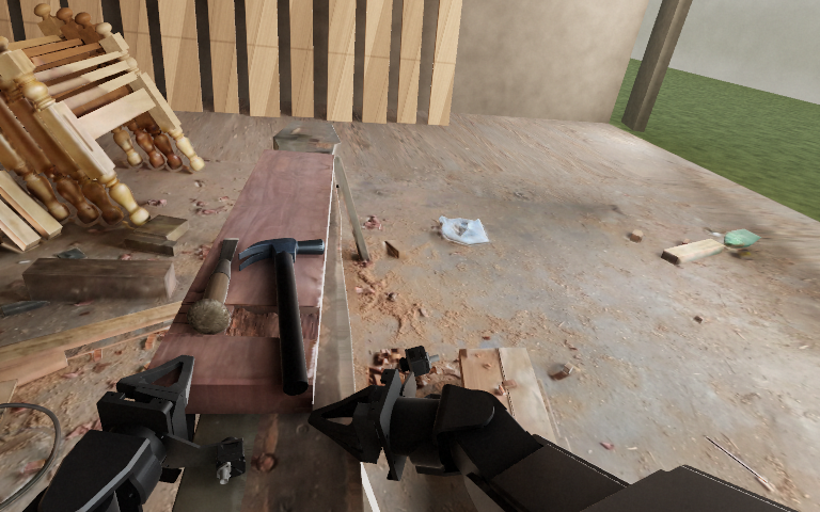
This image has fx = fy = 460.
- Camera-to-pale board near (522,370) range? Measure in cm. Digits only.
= 110.0
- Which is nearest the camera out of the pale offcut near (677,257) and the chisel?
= chisel
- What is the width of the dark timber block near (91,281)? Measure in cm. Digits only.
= 12.2
